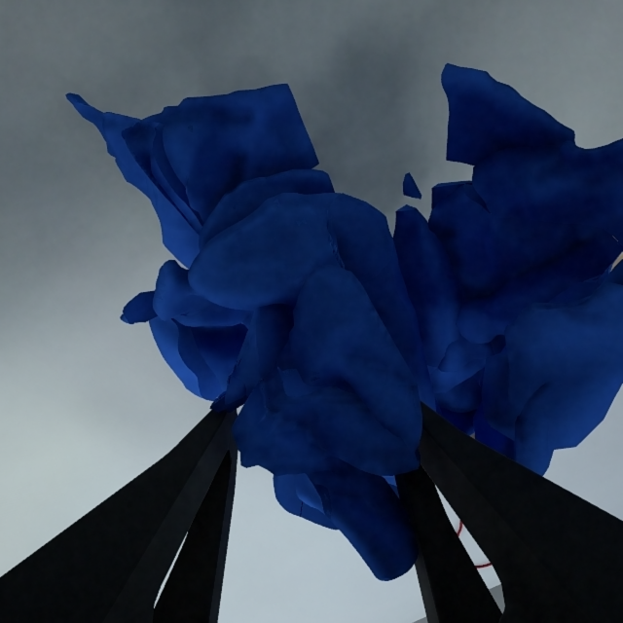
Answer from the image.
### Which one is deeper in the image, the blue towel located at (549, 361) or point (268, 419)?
That would be point (268, 419).

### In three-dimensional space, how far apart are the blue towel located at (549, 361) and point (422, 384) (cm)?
~7.2 cm

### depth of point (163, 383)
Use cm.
About 30.1 cm.

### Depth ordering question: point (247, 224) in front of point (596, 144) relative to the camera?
Yes.

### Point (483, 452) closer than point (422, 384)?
Yes.

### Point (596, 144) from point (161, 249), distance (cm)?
About 27.1 cm, straight-line.

